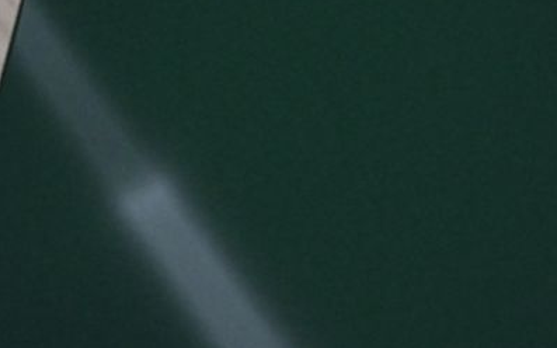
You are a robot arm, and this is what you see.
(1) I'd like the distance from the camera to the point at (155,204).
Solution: approximately 84 millimeters
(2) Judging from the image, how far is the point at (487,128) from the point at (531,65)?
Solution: approximately 10 millimeters
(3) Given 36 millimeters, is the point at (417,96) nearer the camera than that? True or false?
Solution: false
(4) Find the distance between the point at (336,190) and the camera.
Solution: approximately 84 millimeters
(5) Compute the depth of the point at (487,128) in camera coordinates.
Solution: approximately 87 millimeters
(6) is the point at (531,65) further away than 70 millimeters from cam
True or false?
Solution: true
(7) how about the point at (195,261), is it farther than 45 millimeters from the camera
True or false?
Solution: true
